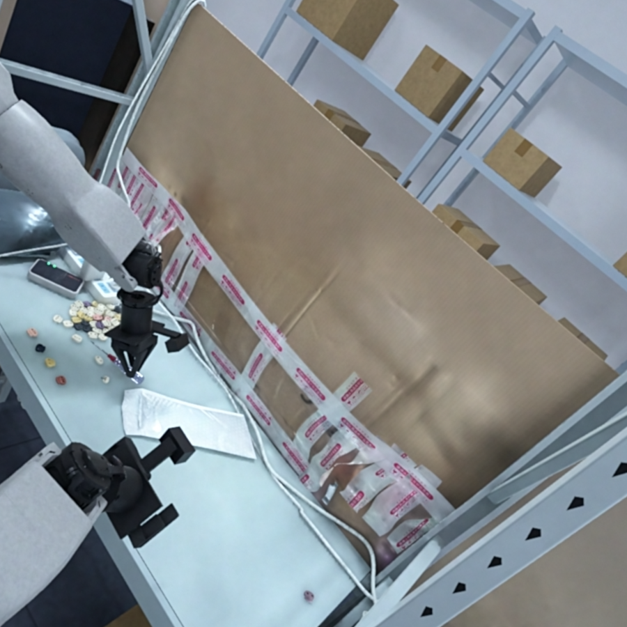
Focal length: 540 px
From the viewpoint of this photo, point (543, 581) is 906 millimetres away.
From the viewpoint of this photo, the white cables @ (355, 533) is 1086 millimetres away.
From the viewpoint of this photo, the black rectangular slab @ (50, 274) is 1144 millimetres away.
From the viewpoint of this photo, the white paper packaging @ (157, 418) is 1029 millimetres away.
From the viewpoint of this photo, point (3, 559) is 451 millimetres away.
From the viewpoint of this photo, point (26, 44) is 1159 millimetres away.
